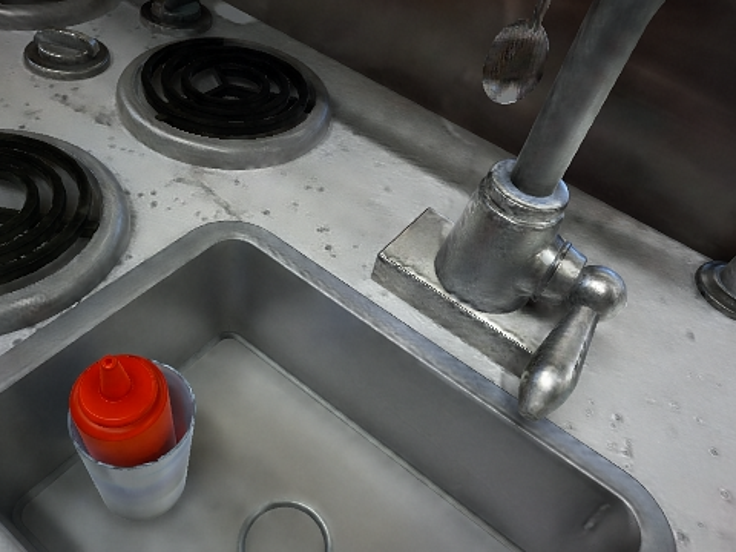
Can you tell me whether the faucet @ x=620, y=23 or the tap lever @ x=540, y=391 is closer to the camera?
faucet
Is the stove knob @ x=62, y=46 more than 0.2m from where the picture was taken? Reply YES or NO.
YES
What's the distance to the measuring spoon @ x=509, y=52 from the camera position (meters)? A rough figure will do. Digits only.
0.31
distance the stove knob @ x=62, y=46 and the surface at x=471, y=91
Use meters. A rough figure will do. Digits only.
0.26
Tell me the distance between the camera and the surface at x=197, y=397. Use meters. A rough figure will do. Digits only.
0.31
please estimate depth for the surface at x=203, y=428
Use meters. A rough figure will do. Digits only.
0.30
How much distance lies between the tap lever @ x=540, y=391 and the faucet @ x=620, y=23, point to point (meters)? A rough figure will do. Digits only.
0.13
